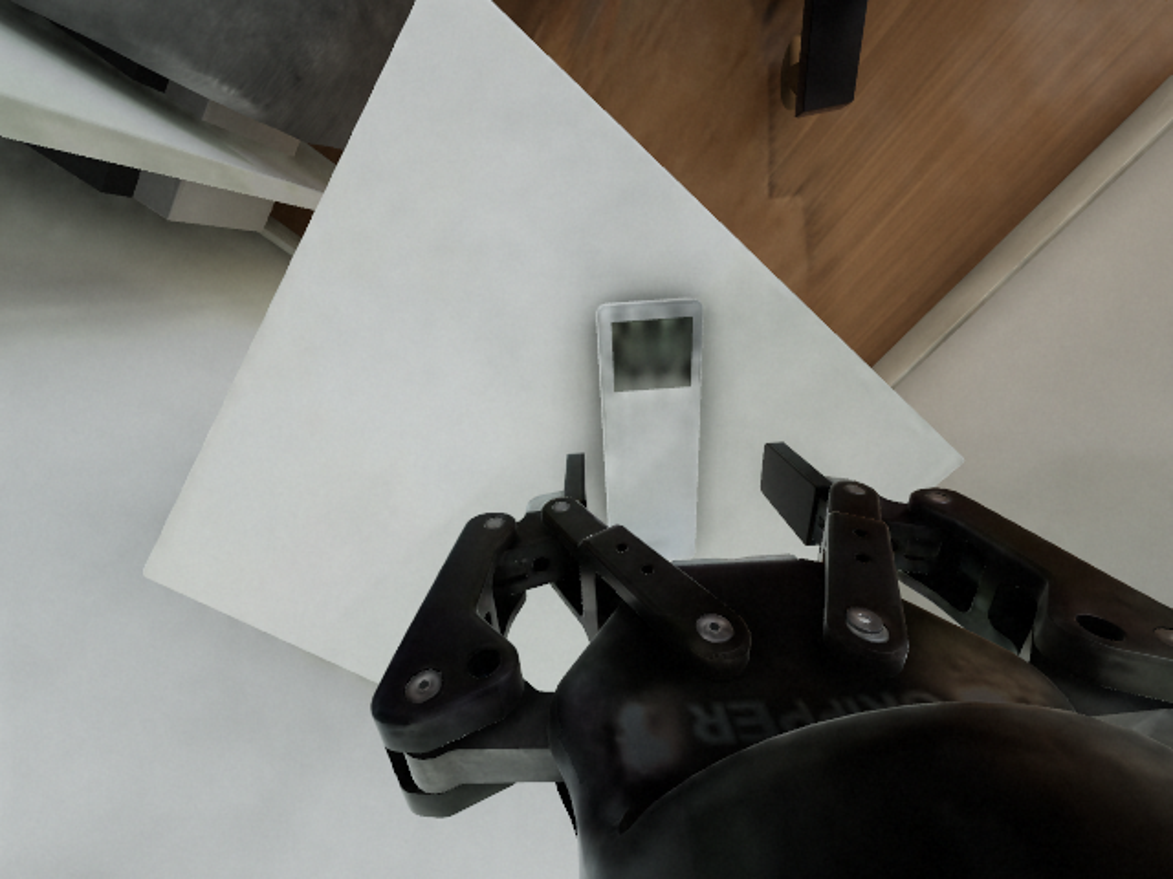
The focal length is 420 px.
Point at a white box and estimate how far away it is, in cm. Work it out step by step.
Pixel: (651, 352)
Opposite edges: (603, 429), (699, 429)
Size in the image = 699 - 603 = 96 px
True size ≈ 4.1 cm
Depth = focal length × true size / size in the image = 420 × 4.1 / 96 = 17.9 cm
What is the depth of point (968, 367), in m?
0.677
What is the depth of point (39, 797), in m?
0.153
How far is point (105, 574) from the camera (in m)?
0.214
